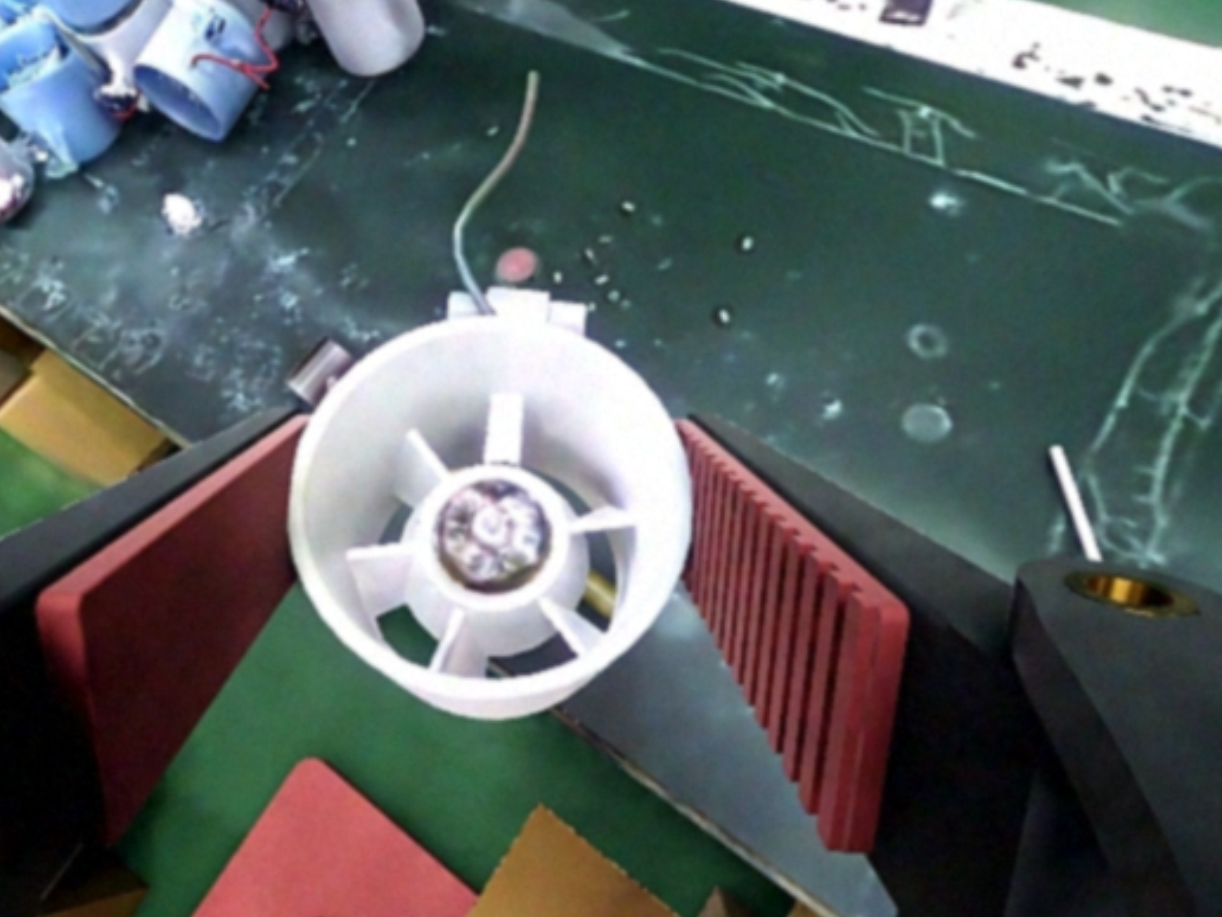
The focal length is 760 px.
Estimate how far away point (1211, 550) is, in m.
0.274
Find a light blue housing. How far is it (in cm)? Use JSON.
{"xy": [183, 91], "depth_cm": 44.5}
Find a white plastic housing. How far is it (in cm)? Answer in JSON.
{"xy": [503, 396], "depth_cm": 13.3}
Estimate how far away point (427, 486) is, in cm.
13.9
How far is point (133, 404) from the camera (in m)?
0.402
